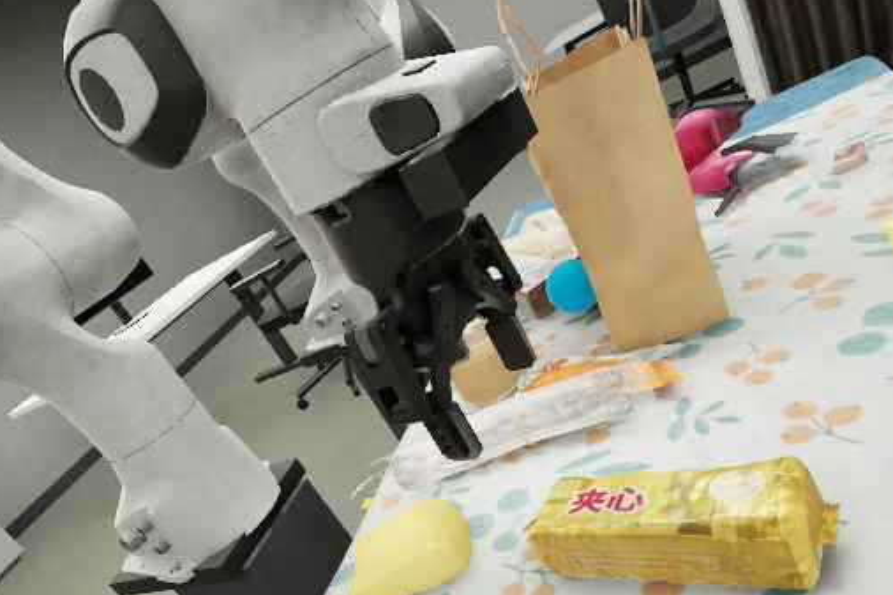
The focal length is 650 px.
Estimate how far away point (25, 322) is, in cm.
57.5
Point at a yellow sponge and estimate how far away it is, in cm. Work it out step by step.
Pixel: (433, 544)
Edge pixels: (353, 580), (467, 524)
Size in the image = sqrt((467 - 353)**2 + (580 - 524)**2) = 127 px
Actual size ~ 10.0 cm
Distance = focal length * actual size / size in the image = 650 * 10.0 / 127 = 51.2 cm
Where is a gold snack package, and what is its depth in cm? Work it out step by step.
Pixel: (613, 521)
Edge pixels: (677, 582), (682, 470)
Size in the image = sqrt((682 - 677)**2 + (582 - 470)**2) = 112 px
Actual size ~ 6.6 cm
Distance = focal length * actual size / size in the image = 650 * 6.6 / 112 = 38.3 cm
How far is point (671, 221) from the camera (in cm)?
56.5
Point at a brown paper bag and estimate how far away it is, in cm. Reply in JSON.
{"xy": [623, 166], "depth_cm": 55.8}
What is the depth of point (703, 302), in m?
0.593
